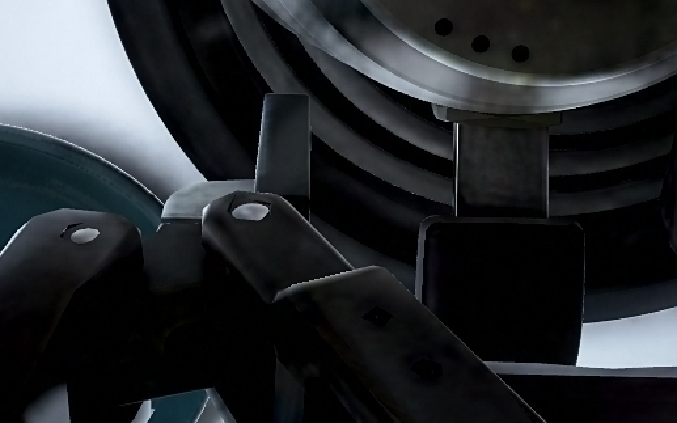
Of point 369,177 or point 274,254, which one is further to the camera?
point 369,177

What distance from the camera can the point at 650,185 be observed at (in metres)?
0.277

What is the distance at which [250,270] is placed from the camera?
0.109 metres

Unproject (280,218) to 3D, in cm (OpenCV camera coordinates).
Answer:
(-0.7, 0.1, 11.9)

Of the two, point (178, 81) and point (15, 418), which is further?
point (178, 81)

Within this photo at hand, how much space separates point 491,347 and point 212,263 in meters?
0.064

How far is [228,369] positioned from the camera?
0.405 ft

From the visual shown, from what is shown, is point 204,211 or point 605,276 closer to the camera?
point 204,211

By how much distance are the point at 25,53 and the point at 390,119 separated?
97 mm

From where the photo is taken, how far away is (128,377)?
0.119 meters

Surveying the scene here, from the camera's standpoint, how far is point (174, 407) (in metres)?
0.302

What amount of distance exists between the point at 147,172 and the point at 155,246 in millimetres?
165

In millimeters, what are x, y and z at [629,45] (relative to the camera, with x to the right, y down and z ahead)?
(41, -24, 145)

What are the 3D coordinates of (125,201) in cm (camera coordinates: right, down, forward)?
(-5.8, -0.3, 27.6)

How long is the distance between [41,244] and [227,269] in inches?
0.81

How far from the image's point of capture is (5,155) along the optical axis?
27.1 centimetres

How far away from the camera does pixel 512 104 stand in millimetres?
157

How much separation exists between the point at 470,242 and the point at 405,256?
0.128 metres

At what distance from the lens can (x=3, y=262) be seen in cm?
10.8

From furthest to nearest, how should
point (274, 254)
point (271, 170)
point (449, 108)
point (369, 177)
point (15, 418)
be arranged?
point (369, 177) > point (449, 108) > point (271, 170) > point (274, 254) > point (15, 418)

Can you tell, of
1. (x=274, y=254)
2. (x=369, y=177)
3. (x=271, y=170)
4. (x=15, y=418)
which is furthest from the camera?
(x=369, y=177)

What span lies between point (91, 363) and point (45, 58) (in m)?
0.169

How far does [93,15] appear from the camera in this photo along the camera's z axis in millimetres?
263
